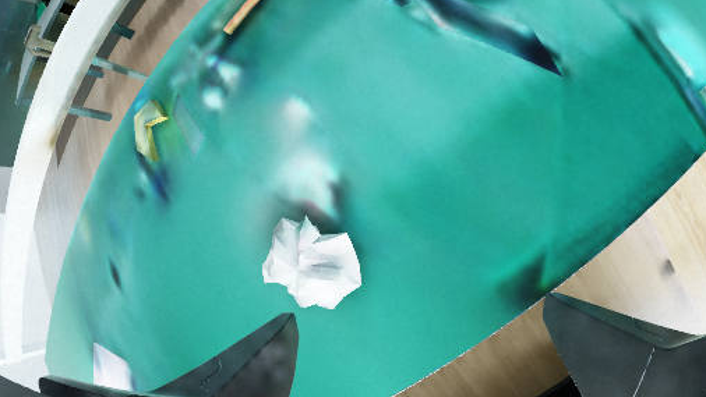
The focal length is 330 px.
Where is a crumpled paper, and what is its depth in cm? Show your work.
Location: (328, 268)
Edges: (271, 248), (361, 285)
Apparent size = sqrt((361 - 271)^2 + (285 - 248)^2) = 97 px
Real size ≈ 8.0 cm
Depth = focal length * real size / apparent size = 330 * 8.0 / 97 = 27.2 cm
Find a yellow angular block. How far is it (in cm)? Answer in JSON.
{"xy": [144, 130], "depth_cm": 34.8}
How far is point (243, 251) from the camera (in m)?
0.316
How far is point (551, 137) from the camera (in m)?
0.237
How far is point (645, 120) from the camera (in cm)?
21.4
